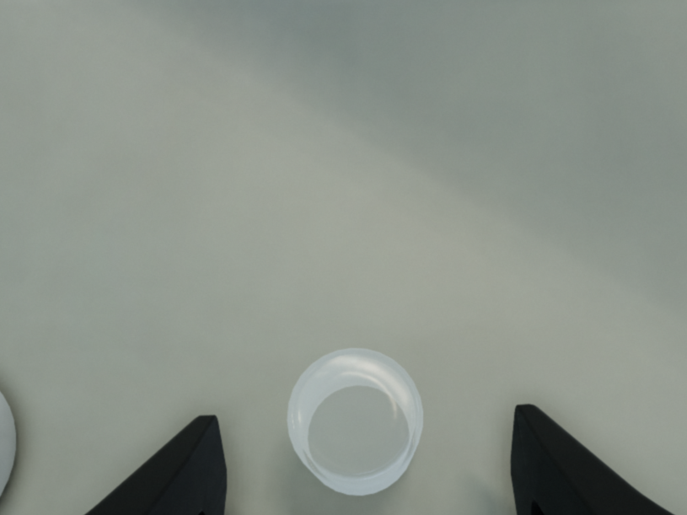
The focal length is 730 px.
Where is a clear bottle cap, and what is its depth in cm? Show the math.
Pixel: (361, 452)
Edge pixels: (306, 369), (406, 468)
Apparent size = √((406 - 306)² + (468 - 369)²) = 141 px
True size ≈ 2.2 cm
Distance from the camera = focal length × true size / apparent size = 730 × 2.2 / 141 = 11.4 cm
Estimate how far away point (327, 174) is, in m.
0.158
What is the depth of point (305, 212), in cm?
15.5
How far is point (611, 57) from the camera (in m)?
0.169
